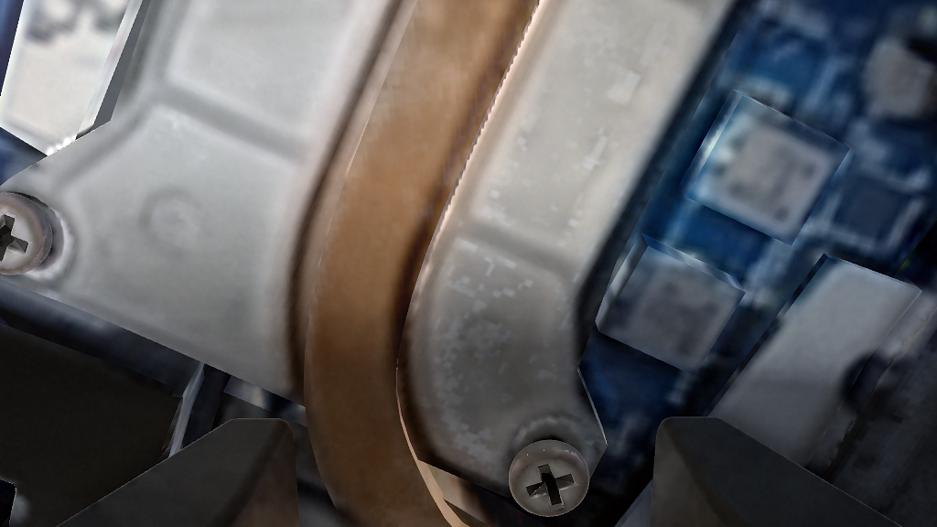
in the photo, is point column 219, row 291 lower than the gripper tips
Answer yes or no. No.
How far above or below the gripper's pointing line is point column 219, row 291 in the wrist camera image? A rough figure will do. 1 cm up in the tool frame.
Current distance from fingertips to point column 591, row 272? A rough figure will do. 2 cm.
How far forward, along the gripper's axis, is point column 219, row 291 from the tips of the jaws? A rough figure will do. Point column 219, row 291: 1 cm.
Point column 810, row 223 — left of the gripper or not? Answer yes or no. no
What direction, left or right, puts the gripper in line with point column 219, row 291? That's left.
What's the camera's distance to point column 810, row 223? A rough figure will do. Roughly 8 cm from the viewpoint.
